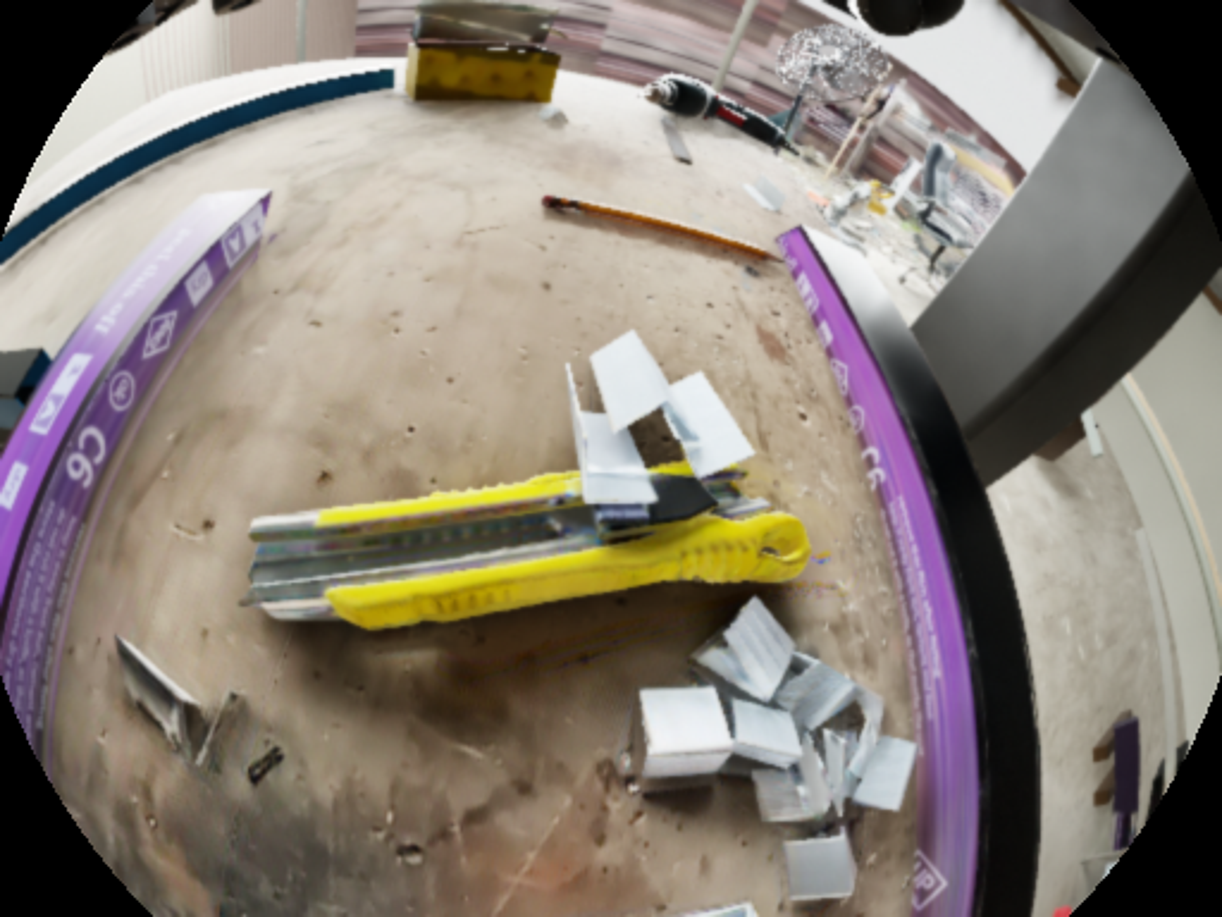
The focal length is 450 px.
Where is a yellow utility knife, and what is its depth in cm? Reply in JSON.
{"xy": [428, 550], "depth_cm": 10.1}
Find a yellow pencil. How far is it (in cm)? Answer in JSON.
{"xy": [688, 230], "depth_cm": 23.2}
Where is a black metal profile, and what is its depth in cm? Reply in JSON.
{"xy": [955, 559], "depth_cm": 12.0}
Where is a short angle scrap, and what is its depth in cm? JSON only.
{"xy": [824, 700], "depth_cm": 10.2}
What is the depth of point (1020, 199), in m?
0.236
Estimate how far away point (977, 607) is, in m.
0.112
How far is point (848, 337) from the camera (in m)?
0.193
